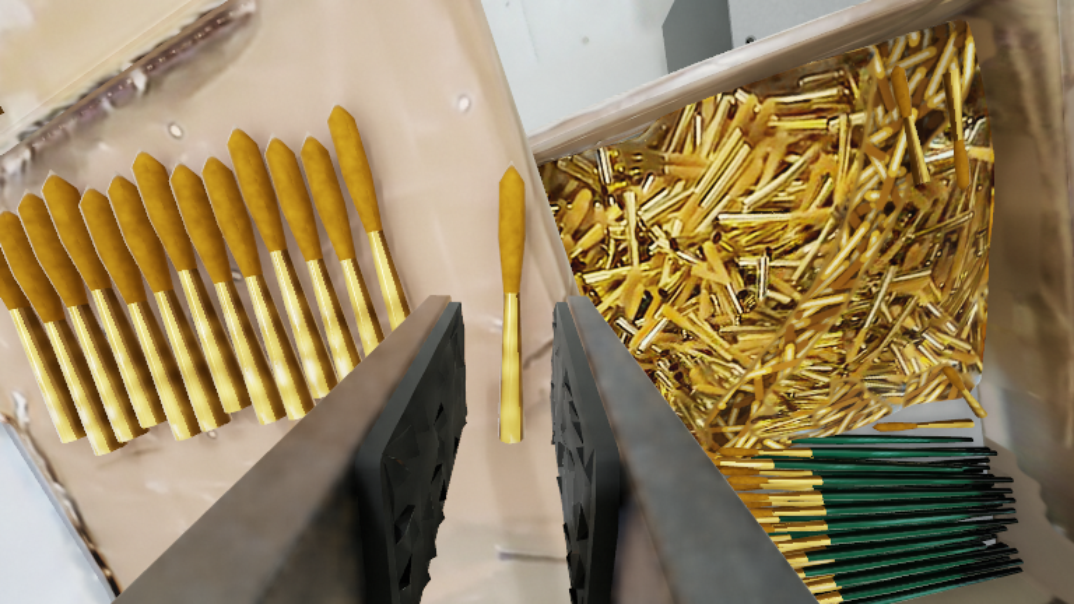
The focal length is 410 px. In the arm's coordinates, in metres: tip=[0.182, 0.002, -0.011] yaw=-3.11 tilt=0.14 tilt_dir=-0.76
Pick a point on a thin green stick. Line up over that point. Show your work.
Thin green stick: at (934, 576)
Spot straight below the gripper: (520, 331)
Error right in the image ≈ 0.296 m
Error up in the image ≈ -0.235 m
Image right, in the arm's axes = (cos(yaw), sin(yaw)) = (cos(-3.11), sin(-3.11)) = (-1.000, -0.032)
Image up, in the arm's axes = (-sin(yaw), cos(yaw)) = (0.032, -1.000)
Move = error right * image right + error up * image up = 0.296 * (-1.000, -0.032) + (-0.235) * (0.032, -1.000) = (-0.304, 0.226) m
New position = tip + move = (0.182, 0.002) + (-0.304, 0.226) = (-0.122, 0.228) m
Length of the move = sqrt((-0.304)^2 + 0.226^2) = 0.379 m
Lined up to begin with (within 0.02 m)? 0.379 >= 0.02, so no
